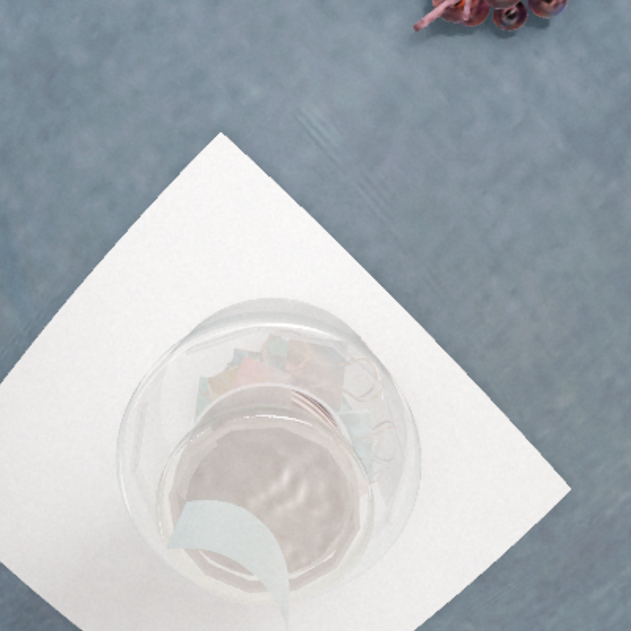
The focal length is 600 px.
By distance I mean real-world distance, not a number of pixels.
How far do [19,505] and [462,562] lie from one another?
21.6 cm

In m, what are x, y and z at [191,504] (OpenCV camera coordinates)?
(-0.024, 0.036, 0.109)

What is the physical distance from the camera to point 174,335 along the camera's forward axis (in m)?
0.248

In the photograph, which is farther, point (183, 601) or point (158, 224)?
point (183, 601)

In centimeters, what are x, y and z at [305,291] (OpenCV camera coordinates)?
(-0.4, -1.0, 24.8)

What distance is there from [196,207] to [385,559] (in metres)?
0.180

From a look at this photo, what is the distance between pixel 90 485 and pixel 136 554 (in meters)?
0.040

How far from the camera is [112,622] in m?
0.265

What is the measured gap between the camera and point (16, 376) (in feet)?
0.810

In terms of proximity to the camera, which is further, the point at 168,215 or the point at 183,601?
the point at 183,601

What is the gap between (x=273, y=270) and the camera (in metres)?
0.247

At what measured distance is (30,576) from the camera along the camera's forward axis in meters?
0.260

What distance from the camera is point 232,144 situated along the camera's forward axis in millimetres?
239

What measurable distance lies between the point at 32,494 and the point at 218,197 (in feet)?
0.535

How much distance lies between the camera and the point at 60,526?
25.7 cm

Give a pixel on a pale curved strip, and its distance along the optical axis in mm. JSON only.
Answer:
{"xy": [196, 518], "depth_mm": 103}

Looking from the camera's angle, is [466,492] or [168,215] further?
[466,492]

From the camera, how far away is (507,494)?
26.3 cm
